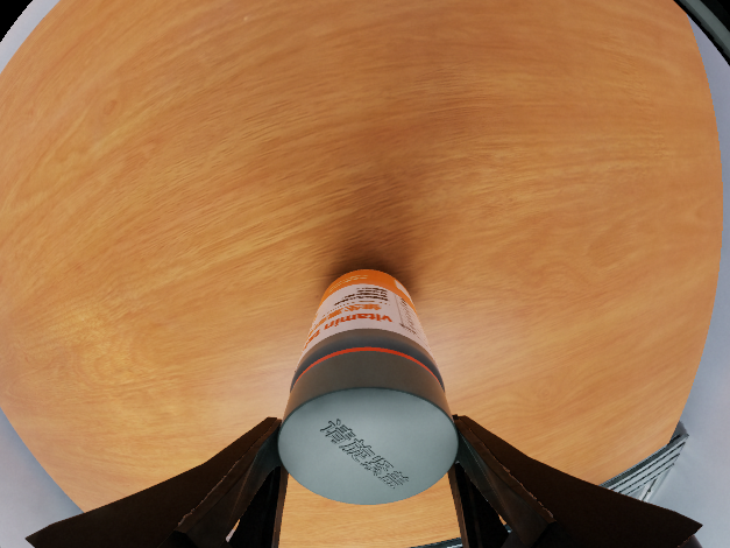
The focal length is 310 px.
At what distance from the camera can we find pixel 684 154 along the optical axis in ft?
0.48

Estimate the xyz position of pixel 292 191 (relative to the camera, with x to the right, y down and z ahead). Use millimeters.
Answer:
(-40, -45, 165)

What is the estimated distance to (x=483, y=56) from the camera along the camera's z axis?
14.1 cm

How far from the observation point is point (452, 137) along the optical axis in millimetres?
156

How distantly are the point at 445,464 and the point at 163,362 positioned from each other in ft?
0.71

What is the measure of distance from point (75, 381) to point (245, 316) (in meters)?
0.24

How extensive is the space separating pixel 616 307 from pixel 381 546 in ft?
1.19

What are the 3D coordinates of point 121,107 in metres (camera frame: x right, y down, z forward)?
(-0.165, -0.115, 0.145)

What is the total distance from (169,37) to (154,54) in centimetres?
1.4

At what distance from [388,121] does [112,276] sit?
0.712ft

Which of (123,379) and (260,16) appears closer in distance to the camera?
(260,16)

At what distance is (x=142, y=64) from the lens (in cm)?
13.7

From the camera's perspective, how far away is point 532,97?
0.15 metres

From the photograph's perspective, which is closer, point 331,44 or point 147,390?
point 331,44

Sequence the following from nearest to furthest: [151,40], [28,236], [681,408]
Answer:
1. [151,40]
2. [28,236]
3. [681,408]

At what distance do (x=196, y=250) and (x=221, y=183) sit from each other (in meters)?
0.04

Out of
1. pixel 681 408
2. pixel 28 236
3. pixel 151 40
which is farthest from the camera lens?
pixel 681 408

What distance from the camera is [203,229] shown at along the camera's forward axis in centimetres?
17.0

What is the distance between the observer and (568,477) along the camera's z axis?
1.60 inches

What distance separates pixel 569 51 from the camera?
135 millimetres

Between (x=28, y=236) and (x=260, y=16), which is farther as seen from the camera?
(x=28, y=236)

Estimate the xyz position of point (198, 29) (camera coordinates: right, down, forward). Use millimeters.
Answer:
(-104, -154, 134)

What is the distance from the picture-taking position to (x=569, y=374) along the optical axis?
0.20 m
